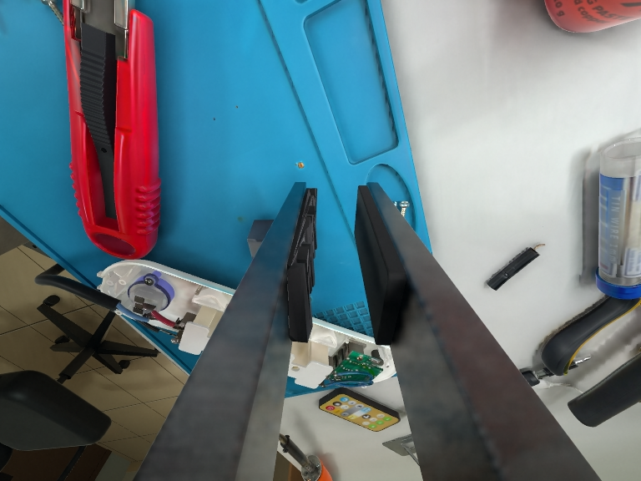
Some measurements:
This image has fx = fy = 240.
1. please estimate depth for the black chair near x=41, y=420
93.8 centimeters.
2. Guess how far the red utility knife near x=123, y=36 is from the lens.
8.8 centimeters.
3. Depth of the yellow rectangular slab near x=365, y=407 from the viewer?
24.5 centimeters.
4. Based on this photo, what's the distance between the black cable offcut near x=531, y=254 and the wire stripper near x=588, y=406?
16.2 centimeters.
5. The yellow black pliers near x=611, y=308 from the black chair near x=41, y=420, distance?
164.4 centimeters.
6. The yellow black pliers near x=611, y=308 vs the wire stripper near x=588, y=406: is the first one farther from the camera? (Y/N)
N.
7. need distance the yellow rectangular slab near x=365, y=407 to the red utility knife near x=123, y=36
31.5 centimeters.
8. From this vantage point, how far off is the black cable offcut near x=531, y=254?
14.7 centimeters.
